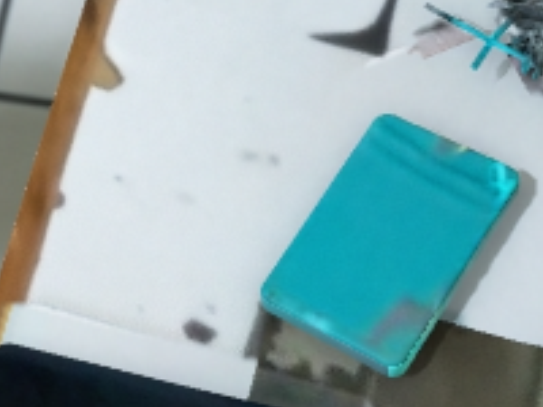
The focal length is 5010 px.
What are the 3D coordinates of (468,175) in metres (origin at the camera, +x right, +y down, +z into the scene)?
(0.082, -0.012, 2.089)

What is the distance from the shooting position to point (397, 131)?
6.892ft

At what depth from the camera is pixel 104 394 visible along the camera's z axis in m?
2.04

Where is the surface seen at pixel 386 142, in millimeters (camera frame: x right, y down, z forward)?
(48, -26, 2098)

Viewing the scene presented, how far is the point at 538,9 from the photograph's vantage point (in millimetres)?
2129

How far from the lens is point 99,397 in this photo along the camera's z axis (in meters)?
2.04

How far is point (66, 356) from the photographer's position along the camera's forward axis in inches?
80.84

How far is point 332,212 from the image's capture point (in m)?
2.08

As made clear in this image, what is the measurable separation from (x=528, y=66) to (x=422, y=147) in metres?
0.06

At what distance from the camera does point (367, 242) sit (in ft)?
6.80

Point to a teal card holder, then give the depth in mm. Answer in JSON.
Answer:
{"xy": [384, 245], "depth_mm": 2073}

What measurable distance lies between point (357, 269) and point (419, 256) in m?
0.03

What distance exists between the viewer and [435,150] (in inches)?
82.50
